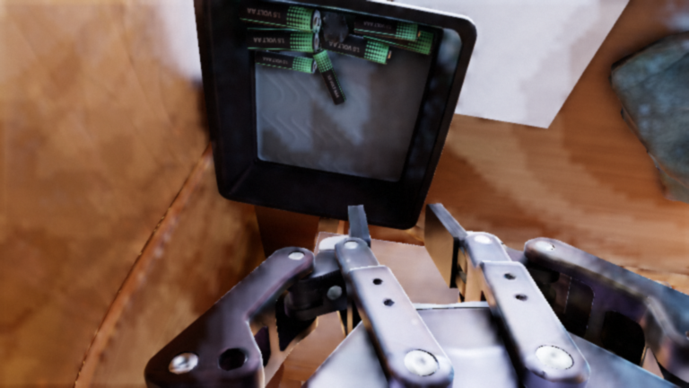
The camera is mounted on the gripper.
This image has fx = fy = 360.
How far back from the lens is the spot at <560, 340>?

7.1 centimeters

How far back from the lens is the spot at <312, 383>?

7.1 centimeters

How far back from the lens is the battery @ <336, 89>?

28.1 centimeters

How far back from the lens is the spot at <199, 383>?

6.9 centimeters

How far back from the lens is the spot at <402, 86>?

28.3 centimeters

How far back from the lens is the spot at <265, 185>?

32.5 centimeters

